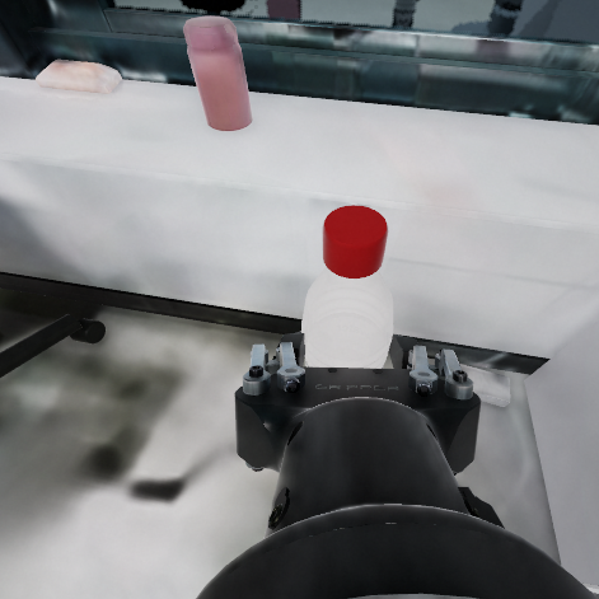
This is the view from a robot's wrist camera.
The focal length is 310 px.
**Question:** Give your best guess for how wide the pink bottle at (220, 93) is.
a: 2.3 centimetres
b: 4.9 centimetres
c: 7.1 centimetres
d: 3.4 centimetres
**Answer:** c

**Question:** Camera distance of the pink bottle at (220, 93)?
a: 25.5 centimetres
b: 45.6 centimetres
c: 8.0 centimetres
d: 14.2 centimetres
**Answer:** b

